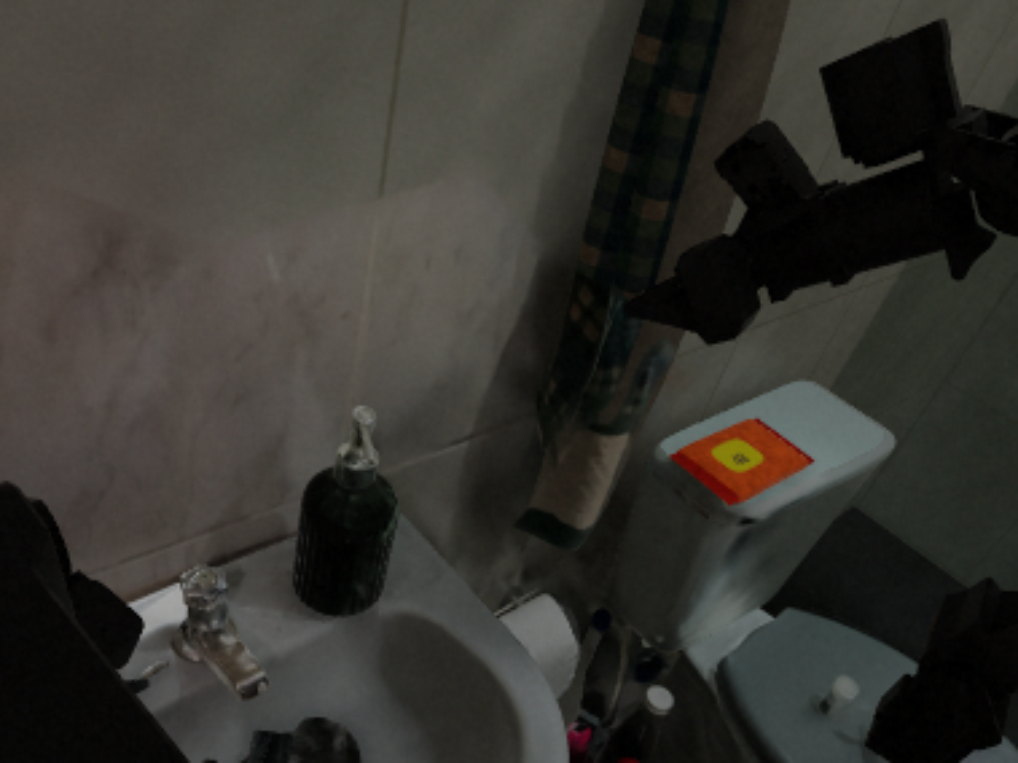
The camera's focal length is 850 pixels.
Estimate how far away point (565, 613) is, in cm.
110.1
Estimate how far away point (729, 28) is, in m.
0.62
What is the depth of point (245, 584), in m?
0.70
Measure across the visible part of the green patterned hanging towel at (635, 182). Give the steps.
Actual size ≈ 6.4 cm
Endpoints: (599, 173), (679, 195)
Size in pixels = √((679 - 599)² + (195 - 173)²) = 83 px
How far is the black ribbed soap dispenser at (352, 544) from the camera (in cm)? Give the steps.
Actual size ≈ 7.2 cm
Endpoints: (298, 538), (391, 549)
Size in pixels = √((391 - 298)² + (549 - 538)²) = 94 px
Depth = focal length · actual size / size in pixels = 850 · 7.2 / 94 = 65.1 cm
